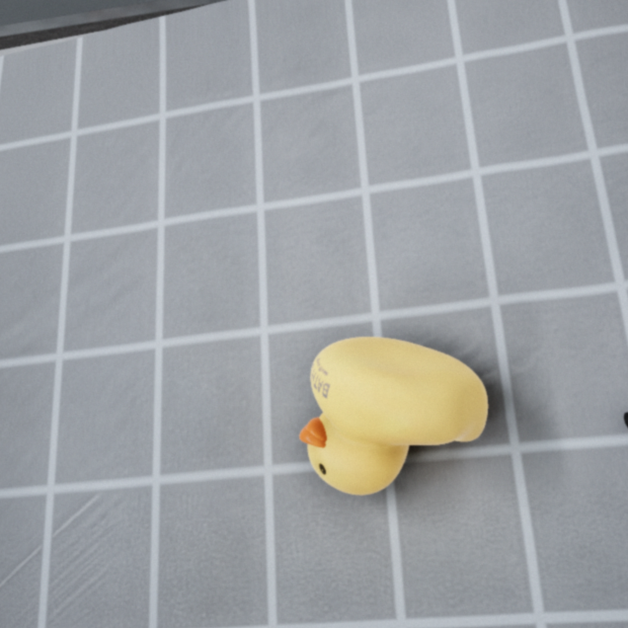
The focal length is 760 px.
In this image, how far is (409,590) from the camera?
22.2 centimetres

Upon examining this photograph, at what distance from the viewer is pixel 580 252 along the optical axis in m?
0.244

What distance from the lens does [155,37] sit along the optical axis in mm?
313

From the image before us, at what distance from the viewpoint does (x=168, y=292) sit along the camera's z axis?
27.3 cm

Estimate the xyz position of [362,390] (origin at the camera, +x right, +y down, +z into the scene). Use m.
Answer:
(0.013, 0.020, 0.200)

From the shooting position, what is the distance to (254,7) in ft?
0.999

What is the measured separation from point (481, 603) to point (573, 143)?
0.152 meters

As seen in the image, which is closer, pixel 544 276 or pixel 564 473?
pixel 564 473

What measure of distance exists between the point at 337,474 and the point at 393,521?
3.0 centimetres

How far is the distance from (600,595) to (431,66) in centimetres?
18.7

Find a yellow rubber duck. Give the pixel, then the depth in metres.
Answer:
(367, 429), 0.204 metres

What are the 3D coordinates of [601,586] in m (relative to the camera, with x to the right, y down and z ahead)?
(0.080, 0.076, 0.210)

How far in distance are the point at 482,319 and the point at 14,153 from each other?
7.97 inches

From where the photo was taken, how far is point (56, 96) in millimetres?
317

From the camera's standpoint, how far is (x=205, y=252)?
0.902 feet

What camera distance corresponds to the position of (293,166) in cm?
27.9

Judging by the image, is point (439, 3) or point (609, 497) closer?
point (609, 497)

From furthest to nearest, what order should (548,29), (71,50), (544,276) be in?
(71,50) > (548,29) > (544,276)
